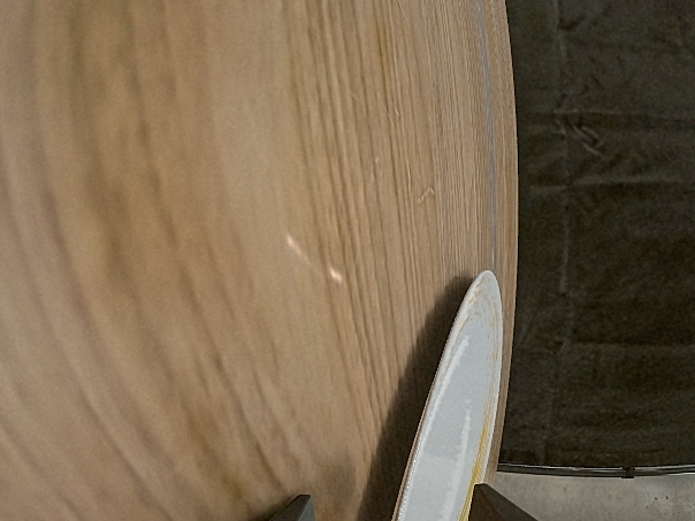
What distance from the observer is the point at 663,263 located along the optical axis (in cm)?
44.7

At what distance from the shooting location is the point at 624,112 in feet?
1.295

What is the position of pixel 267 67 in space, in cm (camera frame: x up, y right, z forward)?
(3.5, -1.5, 6.3)

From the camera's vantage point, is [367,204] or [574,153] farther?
[574,153]

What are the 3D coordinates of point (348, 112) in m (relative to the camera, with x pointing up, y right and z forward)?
(0.037, 0.000, 0.089)

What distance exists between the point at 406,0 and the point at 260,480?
154 mm

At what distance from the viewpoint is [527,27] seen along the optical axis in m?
0.426

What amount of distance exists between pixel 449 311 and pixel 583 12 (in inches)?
19.85

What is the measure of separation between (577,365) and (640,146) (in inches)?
16.31

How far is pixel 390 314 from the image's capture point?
119mm

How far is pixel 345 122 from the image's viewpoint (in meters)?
0.088

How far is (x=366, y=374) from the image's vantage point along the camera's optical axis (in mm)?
106

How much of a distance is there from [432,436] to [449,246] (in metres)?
0.093

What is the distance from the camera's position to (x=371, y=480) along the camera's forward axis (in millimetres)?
114

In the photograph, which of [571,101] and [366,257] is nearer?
[366,257]

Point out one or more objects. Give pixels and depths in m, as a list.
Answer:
- white plate (478, 323): 0.216 m

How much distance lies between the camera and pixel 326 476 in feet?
0.290

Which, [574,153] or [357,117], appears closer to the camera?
[357,117]
